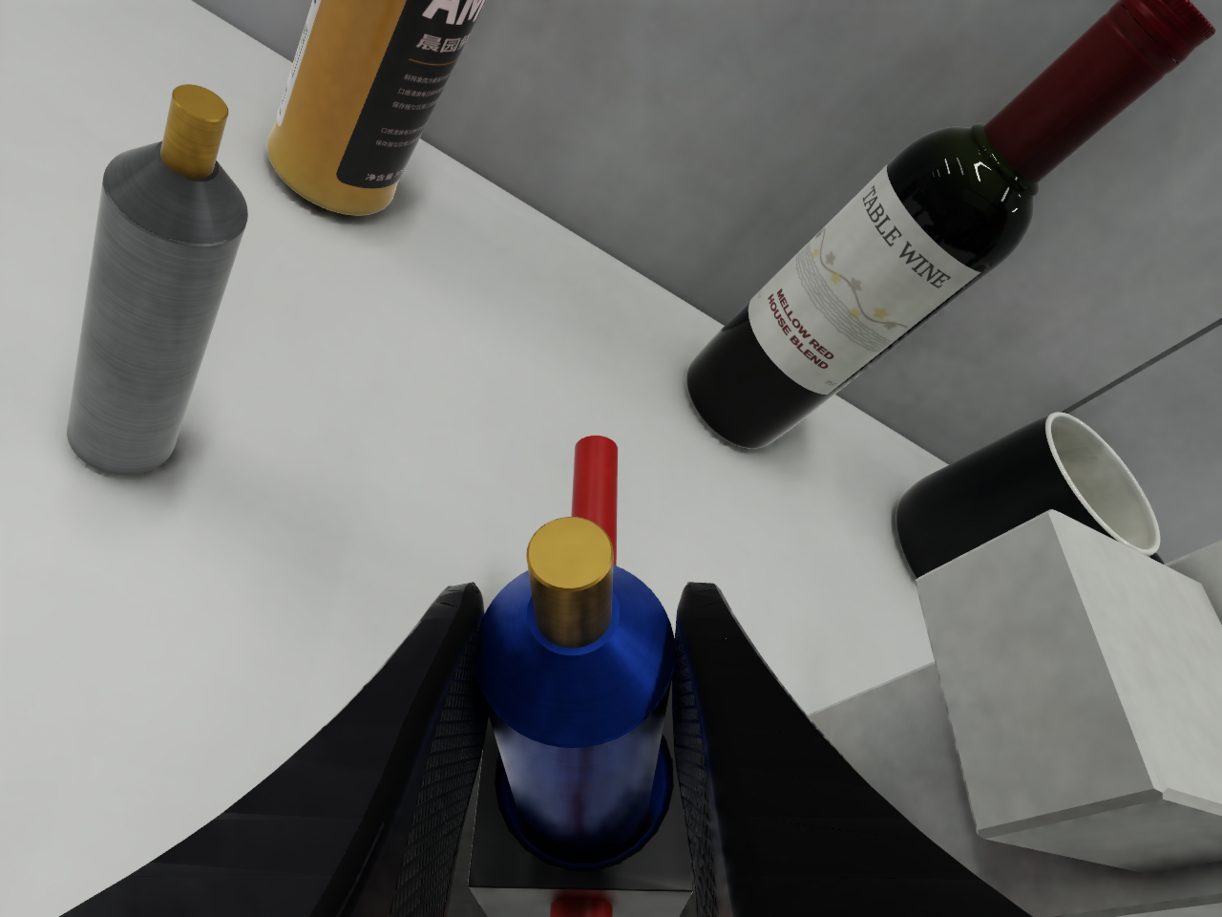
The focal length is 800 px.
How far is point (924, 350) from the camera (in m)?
0.459
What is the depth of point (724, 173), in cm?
39.3
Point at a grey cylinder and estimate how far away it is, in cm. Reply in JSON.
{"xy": [152, 233], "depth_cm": 16.5}
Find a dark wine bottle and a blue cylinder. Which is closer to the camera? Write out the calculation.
Dark wine bottle: pixel (823, 340), depth ~ 34.8 cm
Blue cylinder: pixel (612, 663), depth ~ 10.2 cm
Comparison: 10.2 < 34.8
Closer to the camera: blue cylinder
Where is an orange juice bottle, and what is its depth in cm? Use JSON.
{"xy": [345, 122], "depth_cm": 30.0}
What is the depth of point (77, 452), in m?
0.228
